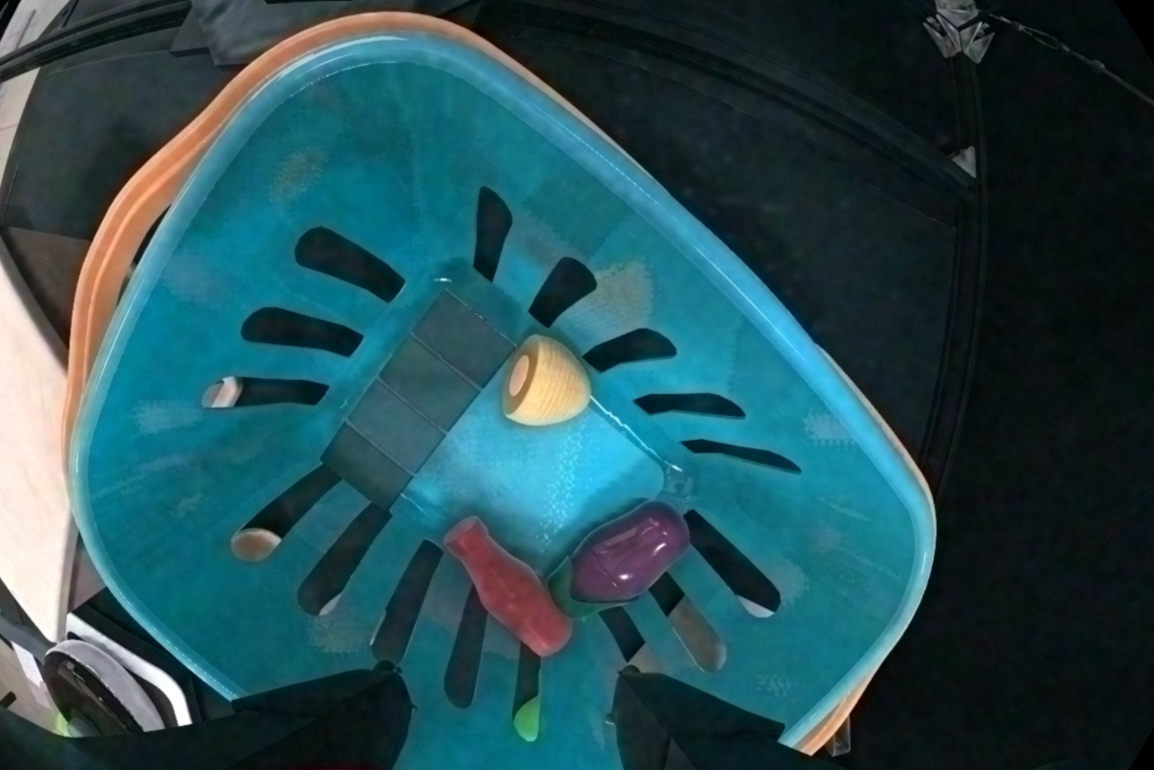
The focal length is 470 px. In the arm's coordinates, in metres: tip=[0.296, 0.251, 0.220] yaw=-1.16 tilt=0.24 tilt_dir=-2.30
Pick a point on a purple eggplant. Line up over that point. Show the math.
Purple eggplant: at (616, 566)
Spot straight below the gripper: (509, 466)
Offset right in the picture ≈ 0.045 m
Offset up in the picture ≈ -0.037 m
Picture right, in the arm's axes = (cos(yaw), sin(yaw)) = (cos(-1.16), sin(-1.16)) = (0.399, -0.917)
Picture up, in the arm's axes = (-sin(yaw), cos(yaw)) = (0.917, 0.399)
Move = offset right · picture right + offset up · picture up = 0.045 · (0.399, -0.917) + (-0.037) · (0.917, 0.399) = (-0.016, -0.056) m
Goal = tip + move = (0.296, 0.251) + (-0.016, -0.056) = (0.280, 0.195) m
Length of the move = √((-0.016)² + (-0.056)²) = 0.058 m
Lined up already (within 0.02 m)? 0.058 ≥ 0.02, so no
